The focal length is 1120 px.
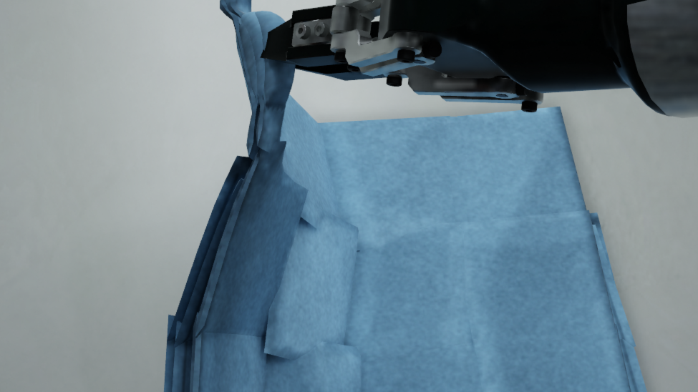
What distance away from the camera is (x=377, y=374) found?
0.594m

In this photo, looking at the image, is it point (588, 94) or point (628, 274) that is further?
point (588, 94)

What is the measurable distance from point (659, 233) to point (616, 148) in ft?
0.189

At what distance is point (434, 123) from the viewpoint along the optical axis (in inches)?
25.86

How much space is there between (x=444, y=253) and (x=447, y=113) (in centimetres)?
9.5

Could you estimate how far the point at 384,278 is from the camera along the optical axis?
24.14 inches

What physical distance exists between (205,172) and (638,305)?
0.257 metres

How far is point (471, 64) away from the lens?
0.414 m

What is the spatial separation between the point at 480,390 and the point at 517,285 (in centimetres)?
6.3

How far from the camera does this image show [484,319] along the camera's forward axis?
607 millimetres

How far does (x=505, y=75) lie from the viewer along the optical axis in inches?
16.77

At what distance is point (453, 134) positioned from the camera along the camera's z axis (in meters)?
0.655

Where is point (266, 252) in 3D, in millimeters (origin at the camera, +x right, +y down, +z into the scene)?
(-38, 26, 516)

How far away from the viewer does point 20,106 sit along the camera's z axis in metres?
0.653

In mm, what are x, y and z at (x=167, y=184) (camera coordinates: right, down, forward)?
(-104, -7, 640)

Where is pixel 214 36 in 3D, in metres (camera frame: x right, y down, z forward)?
(-0.082, -0.097, 0.681)

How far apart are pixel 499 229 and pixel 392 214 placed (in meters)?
0.060

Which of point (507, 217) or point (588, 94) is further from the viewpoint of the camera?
point (588, 94)

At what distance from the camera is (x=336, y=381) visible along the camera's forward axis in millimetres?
576

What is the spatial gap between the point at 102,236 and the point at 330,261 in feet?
0.438

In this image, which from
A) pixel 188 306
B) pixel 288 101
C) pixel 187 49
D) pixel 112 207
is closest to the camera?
pixel 188 306

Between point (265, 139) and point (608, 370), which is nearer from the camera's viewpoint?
point (265, 139)

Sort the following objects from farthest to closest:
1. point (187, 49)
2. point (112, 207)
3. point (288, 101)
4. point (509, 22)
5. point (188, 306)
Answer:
point (187, 49)
point (112, 207)
point (288, 101)
point (188, 306)
point (509, 22)
